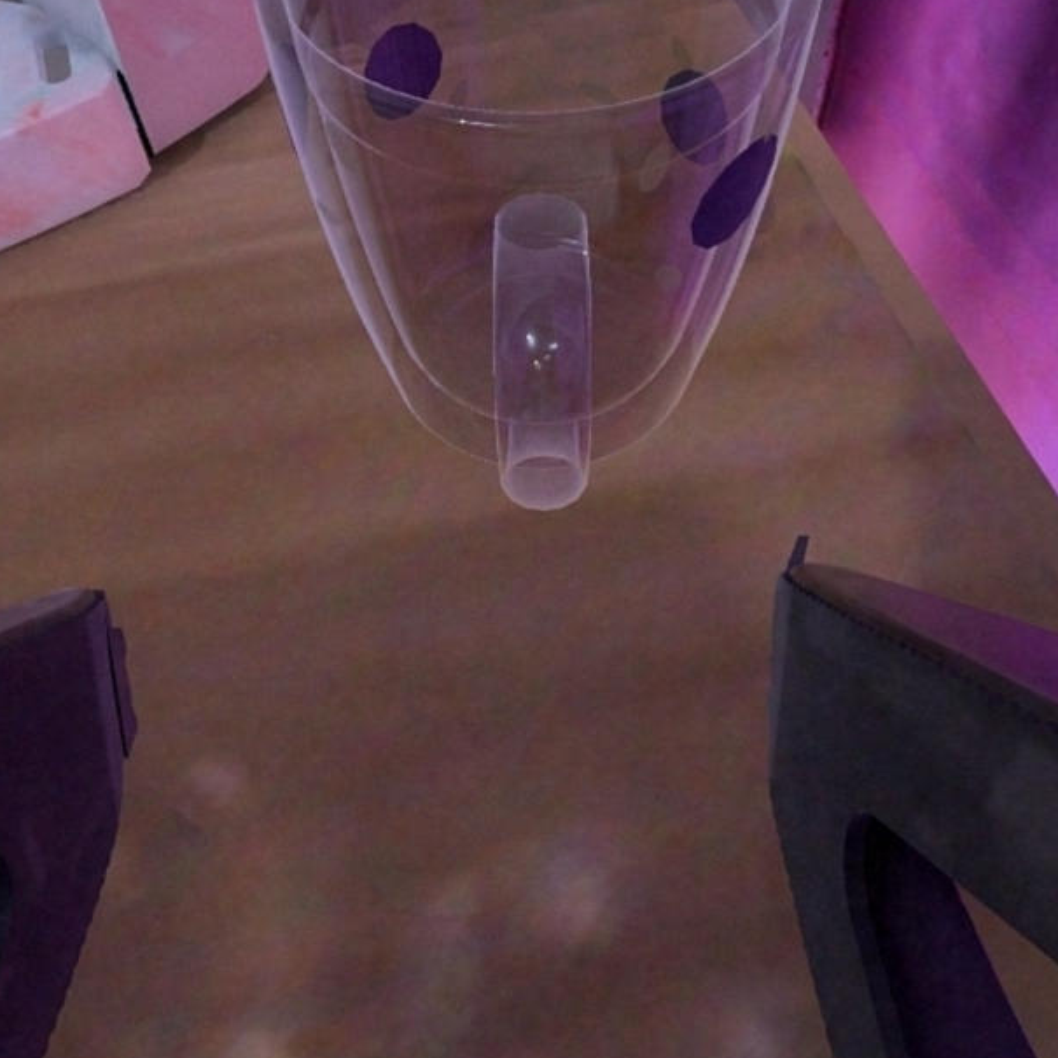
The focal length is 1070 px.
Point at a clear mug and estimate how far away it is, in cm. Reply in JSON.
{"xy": [534, 37], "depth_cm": 18.3}
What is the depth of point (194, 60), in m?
0.229
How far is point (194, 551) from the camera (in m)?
0.183
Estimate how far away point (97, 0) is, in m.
0.205
